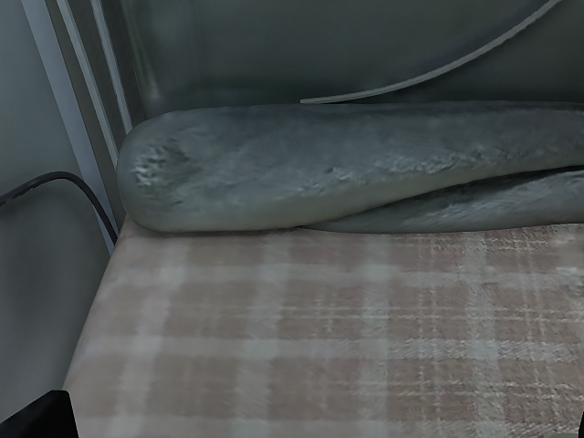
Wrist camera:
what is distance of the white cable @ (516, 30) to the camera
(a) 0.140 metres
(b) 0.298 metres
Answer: b
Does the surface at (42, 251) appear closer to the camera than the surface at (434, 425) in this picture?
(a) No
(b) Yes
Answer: a
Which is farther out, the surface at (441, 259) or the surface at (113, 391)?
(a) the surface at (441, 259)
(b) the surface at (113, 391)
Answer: a
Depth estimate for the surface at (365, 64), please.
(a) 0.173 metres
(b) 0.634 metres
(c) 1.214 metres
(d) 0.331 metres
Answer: d
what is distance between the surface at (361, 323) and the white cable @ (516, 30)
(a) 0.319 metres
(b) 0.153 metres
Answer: b
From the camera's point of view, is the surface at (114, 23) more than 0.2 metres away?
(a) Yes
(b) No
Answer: a
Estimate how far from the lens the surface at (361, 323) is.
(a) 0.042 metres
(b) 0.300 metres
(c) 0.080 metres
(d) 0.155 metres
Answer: b
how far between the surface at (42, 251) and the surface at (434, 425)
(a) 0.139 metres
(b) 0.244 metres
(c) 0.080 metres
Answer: b
